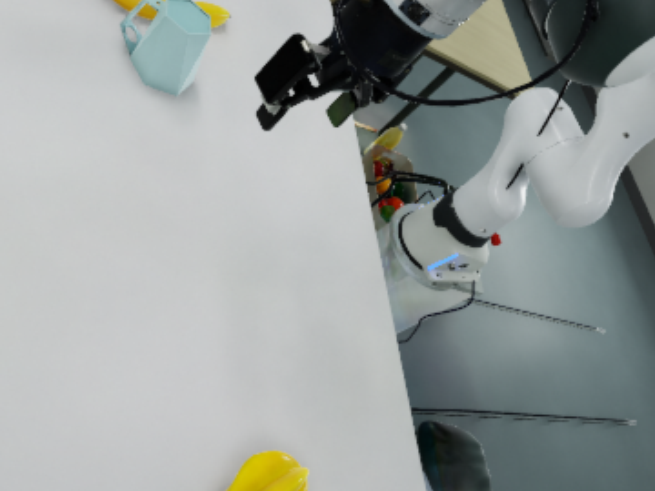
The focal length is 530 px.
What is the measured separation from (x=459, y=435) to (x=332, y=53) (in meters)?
1.544

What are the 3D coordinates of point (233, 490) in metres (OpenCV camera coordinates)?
(-0.088, 0.235, 0.510)

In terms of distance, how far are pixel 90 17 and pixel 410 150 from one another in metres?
1.794

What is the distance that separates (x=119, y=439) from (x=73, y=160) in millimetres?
314

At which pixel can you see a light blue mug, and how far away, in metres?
(159, 59), 0.697 metres

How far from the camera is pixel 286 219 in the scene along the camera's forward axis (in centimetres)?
76.3

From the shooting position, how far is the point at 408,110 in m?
2.145

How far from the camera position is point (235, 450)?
57.7 cm

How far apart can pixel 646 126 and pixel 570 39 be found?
48.5 centimetres

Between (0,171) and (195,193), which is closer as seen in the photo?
(0,171)

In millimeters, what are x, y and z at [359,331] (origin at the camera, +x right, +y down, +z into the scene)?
(47, 123, 744)

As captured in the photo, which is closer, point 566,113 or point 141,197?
point 141,197

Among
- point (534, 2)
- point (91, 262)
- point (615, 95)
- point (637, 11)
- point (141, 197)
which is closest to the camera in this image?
point (637, 11)

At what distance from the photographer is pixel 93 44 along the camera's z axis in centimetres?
71.3

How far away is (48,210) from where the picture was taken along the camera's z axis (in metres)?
0.584

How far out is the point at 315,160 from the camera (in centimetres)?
85.1

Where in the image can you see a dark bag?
(448, 479)

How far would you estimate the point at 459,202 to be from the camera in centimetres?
97.3

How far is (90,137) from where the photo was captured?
0.650 metres
